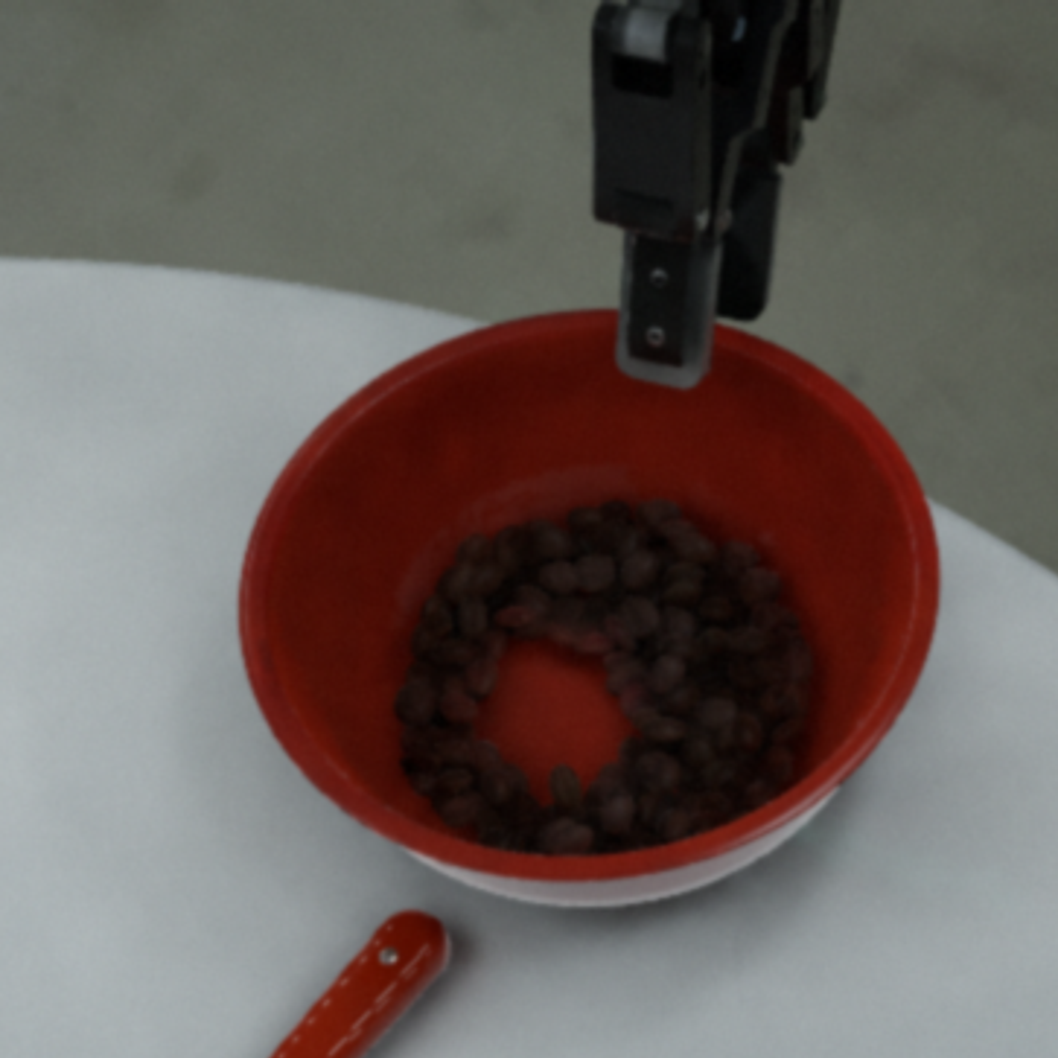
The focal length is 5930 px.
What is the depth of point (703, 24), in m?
1.314
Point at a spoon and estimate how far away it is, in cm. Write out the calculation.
Location: (368, 1001)
Edge pixels: (312, 1005), (367, 1051)
Size in the image = sqrt((367 - 312)^2 + (1051 - 1005)^2) = 72 px
Real size: about 1.7 cm
Distance from the camera = focal length * real size / size in the image = 5930 * 1.7 / 72 = 140.0 cm
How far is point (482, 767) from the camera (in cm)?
140.3
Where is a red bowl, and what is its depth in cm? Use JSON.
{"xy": [351, 482], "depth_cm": 141.5}
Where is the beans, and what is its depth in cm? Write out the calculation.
Location: (779, 686)
Edge pixels: (717, 691), (810, 679)
Size in the image = sqrt((810 - 717)^2 + (691 - 679)^2) = 94 px
Real size: about 2.3 cm
Distance from the camera = focal length * real size / size in the image = 5930 * 2.3 / 94 = 145.1 cm
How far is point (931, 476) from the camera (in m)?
2.359
